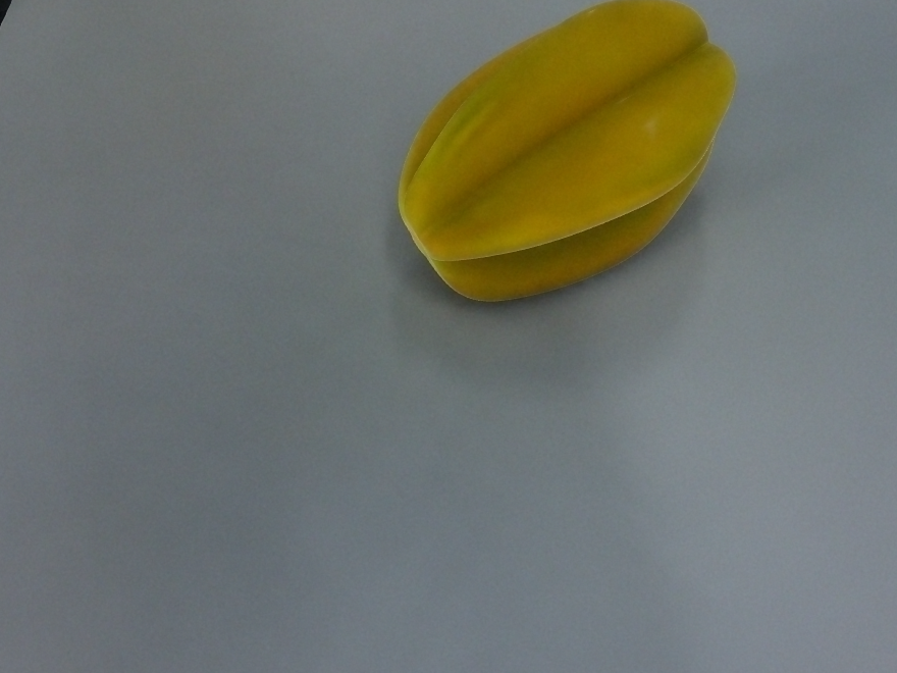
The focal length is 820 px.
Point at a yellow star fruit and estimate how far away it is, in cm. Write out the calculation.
Pixel: (585, 164)
Endpoints: (421, 251), (723, 50)
Span in the image = sqrt((723 - 421)**2 + (251 - 50)**2) = 363 px
Physical span ~ 10.4 cm
Distance from the camera = focal length * physical span / span in the image = 820 * 10.4 / 363 = 23.5 cm
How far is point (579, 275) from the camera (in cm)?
24.5
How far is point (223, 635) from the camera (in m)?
0.20
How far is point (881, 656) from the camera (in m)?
0.17
